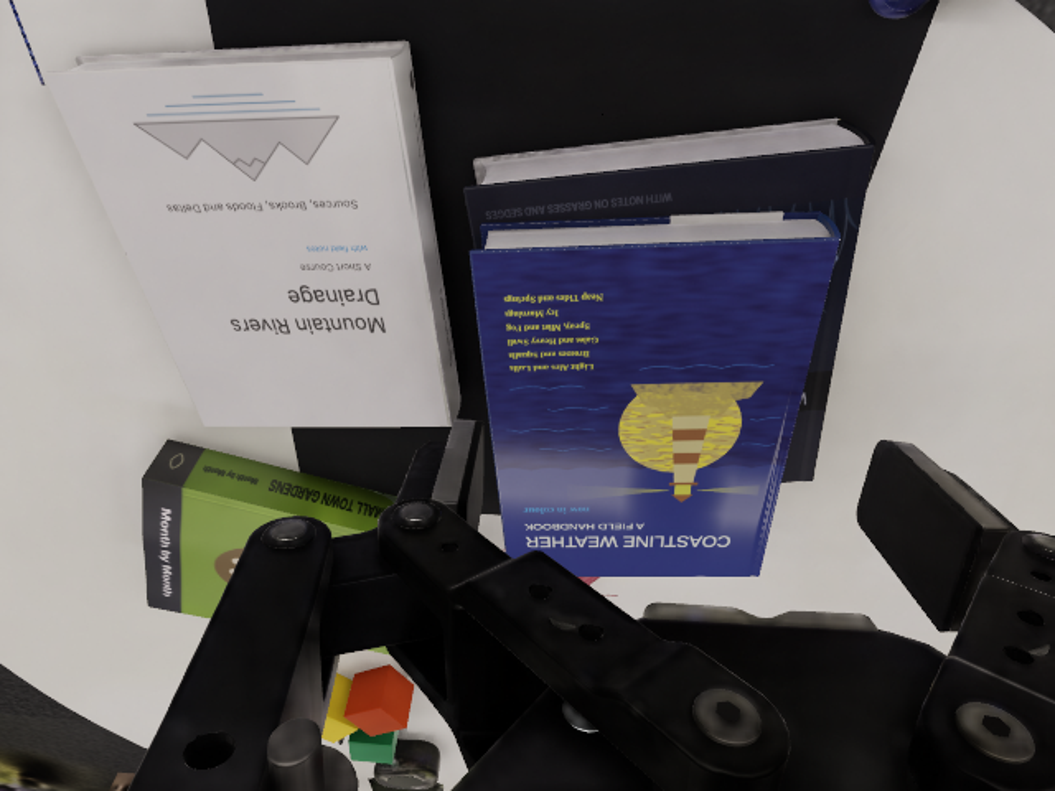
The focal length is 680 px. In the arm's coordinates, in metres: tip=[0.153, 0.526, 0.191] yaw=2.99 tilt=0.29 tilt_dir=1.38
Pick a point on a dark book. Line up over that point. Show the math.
Dark book: pixel (559, 180)
Where the gripper would land: (608, 107)
Offset right in the picture ≈ -0.025 m
Offset up in the picture ≈ -0.024 m
Picture right, in the arm's axes = (cos(yaw), sin(yaw)) = (cos(2.99), sin(2.99)) = (-0.989, 0.151)
Picture up, in the arm's axes = (-sin(yaw), cos(yaw)) = (-0.151, -0.989)
Move = offset right × picture right + offset up × picture up = -0.025 × (-0.989, 0.151) + (-0.024) × (-0.151, -0.989) = (0.028, 0.020) m
New position = tip + move = (0.153, 0.526) + (0.028, 0.020) = (0.181, 0.546) m
Distance to move = √(0.028² + 0.020²) = 0.034 m
Already lined up (within 0.02 m)? 0.034 ≥ 0.02, so no
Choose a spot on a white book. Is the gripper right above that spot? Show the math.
White book: pixel (269, 325)
Where the gripper would land: (608, 107)
Offset right in the picture ≈ -0.203 m
Offset up in the picture ≈ -0.129 m
Picture right, in the arm's axes = (cos(yaw), sin(yaw)) = (cos(2.99), sin(2.99)) = (-0.989, 0.151)
Picture up, in the arm's axes = (-sin(yaw), cos(yaw)) = (-0.151, -0.989)
Move = offset right × picture right + offset up × picture up = -0.203 × (-0.989, 0.151) + (-0.129) × (-0.151, -0.989) = (0.220, 0.097) m
New position = tip + move = (0.153, 0.526) + (0.220, 0.097) = (0.373, 0.623) m
Distance to move = √(0.220² + 0.097²) = 0.240 m
Lined up (within 0.02 m)? 0.240 ≥ 0.02, so no
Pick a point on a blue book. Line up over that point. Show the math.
Blue book: pixel (623, 361)
Where the gripper would land: (608, 107)
Offset right in the picture ≈ 0.016 m
Offset up in the picture ≈ -0.112 m
Picture right, in the arm's axes = (cos(yaw), sin(yaw)) = (cos(2.99), sin(2.99)) = (-0.989, 0.151)
Picture up, in the arm's axes = (-sin(yaw), cos(yaw)) = (-0.151, -0.989)
Move = offset right × picture right + offset up × picture up = 0.016 × (-0.989, 0.151) + (-0.112) × (-0.151, -0.989) = (0.001, 0.113) m
New position = tip + move = (0.153, 0.526) + (0.001, 0.113) = (0.154, 0.639) m
Distance to move = √(0.001² + 0.113²) = 0.113 m
Already lined up (within 0.02 m)? 0.113 ≥ 0.02, so no
